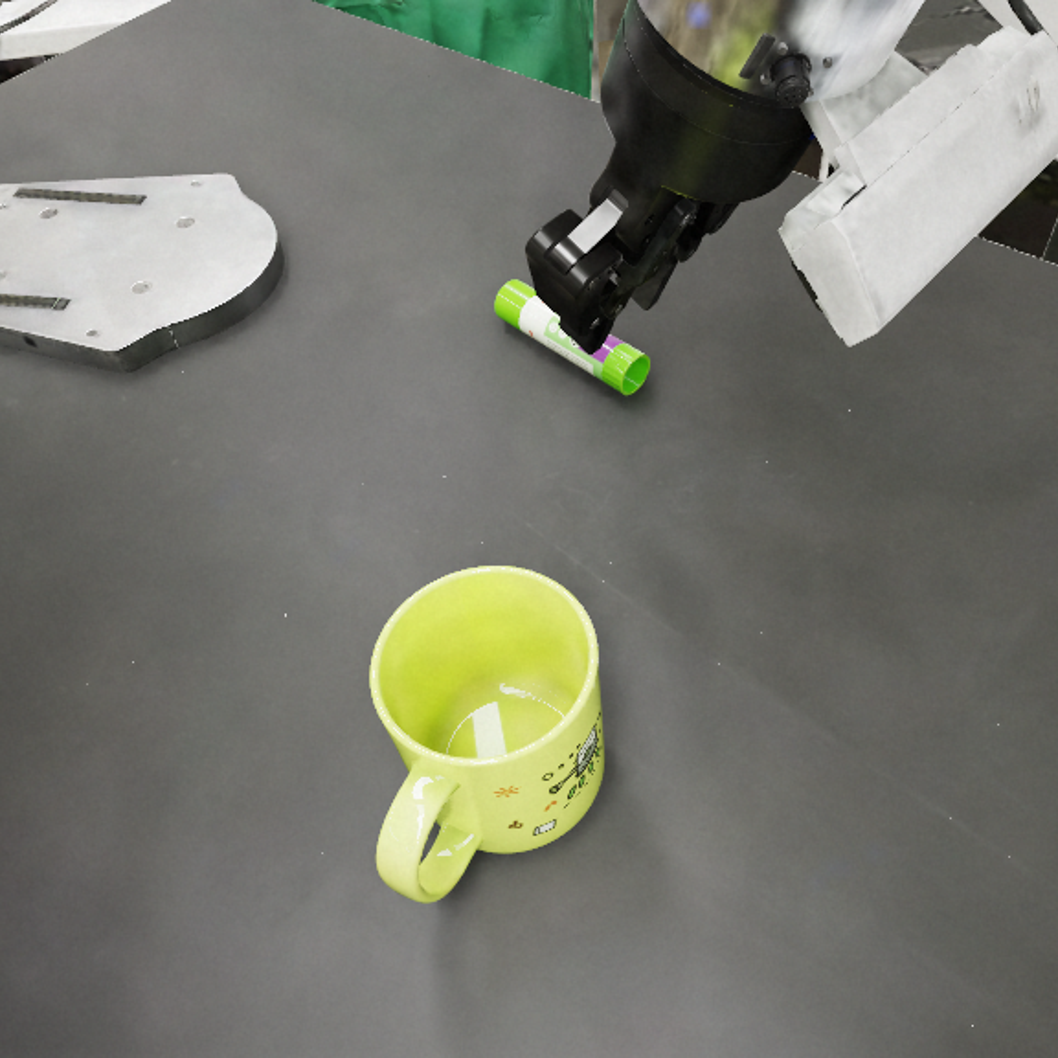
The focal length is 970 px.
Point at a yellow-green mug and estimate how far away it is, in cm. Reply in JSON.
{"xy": [515, 722], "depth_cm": 44.3}
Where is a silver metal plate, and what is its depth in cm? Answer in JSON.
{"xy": [89, 245], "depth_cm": 65.1}
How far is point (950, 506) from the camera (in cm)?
52.3
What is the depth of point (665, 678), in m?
0.464
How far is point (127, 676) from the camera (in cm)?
47.2
